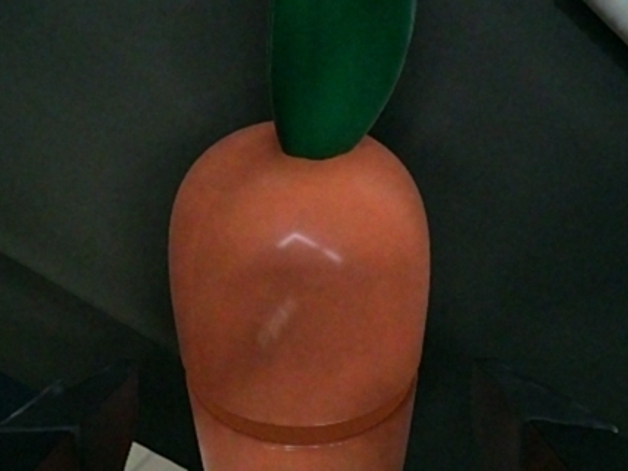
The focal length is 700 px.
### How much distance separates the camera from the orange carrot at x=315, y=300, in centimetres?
I'd estimate 8.9 centimetres.

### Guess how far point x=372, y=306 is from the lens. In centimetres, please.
9.2 centimetres, roughly.

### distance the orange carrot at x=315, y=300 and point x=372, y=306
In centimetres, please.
They're about 0.8 centimetres apart.

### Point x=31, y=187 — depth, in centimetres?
I'd estimate 12.3 centimetres.

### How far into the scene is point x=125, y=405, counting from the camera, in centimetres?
Estimated at 12.1 centimetres.

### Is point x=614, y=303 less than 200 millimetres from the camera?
yes

